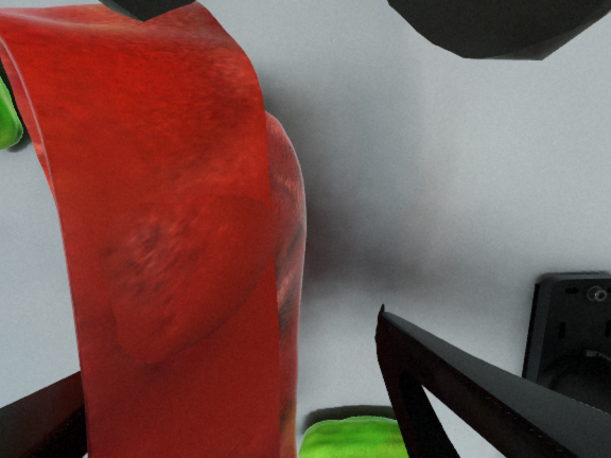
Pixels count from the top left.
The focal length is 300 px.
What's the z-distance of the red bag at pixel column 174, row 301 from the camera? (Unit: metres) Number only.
0.048
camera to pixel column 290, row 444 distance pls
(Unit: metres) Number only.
0.126
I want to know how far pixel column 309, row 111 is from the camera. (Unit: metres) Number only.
0.232
